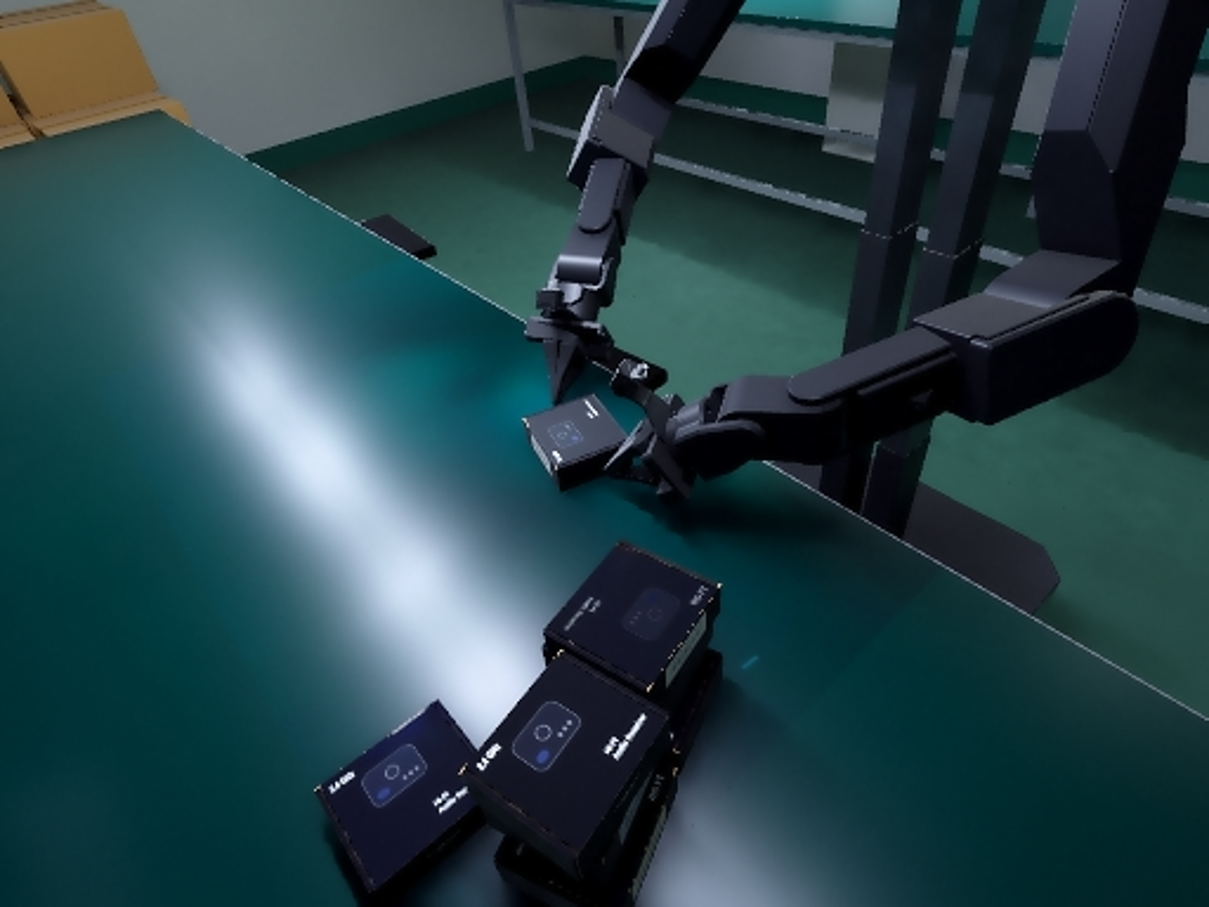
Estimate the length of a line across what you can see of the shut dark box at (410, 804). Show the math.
Physical size ≈ 9.8 cm
Edge pixels: (369, 748), (448, 854)
Size in the image = √((448 - 369)² + (854 - 748)²) = 132 px
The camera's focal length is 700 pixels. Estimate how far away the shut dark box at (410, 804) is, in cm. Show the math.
Distance from the camera = focal length × physical size / size in the image = 700 × 9.8 / 132 = 52.0 cm
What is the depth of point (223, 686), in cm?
63.5
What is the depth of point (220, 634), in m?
0.679
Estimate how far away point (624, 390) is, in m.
0.672
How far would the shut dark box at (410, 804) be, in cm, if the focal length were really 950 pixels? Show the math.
Distance from the camera = focal length × physical size / size in the image = 950 × 9.8 / 132 = 70.5 cm
